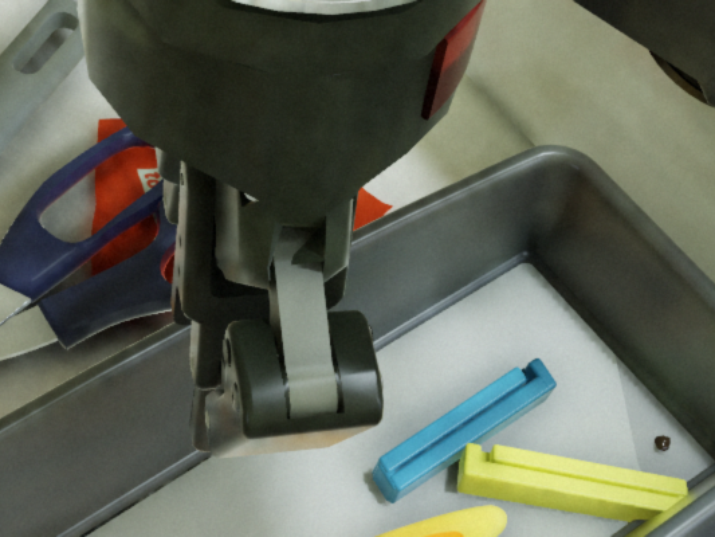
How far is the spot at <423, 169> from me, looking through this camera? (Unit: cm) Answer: 59.1
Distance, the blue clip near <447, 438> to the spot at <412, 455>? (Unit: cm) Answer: 1.2
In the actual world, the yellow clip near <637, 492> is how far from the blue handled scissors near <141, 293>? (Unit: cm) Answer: 15.1
